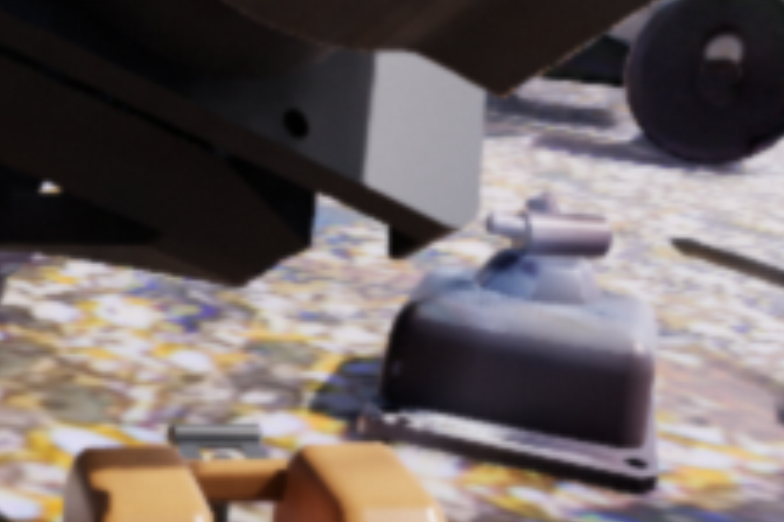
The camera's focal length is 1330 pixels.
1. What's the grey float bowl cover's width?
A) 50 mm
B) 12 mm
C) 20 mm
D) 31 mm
A
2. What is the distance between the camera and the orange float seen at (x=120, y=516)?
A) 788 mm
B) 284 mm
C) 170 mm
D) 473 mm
C
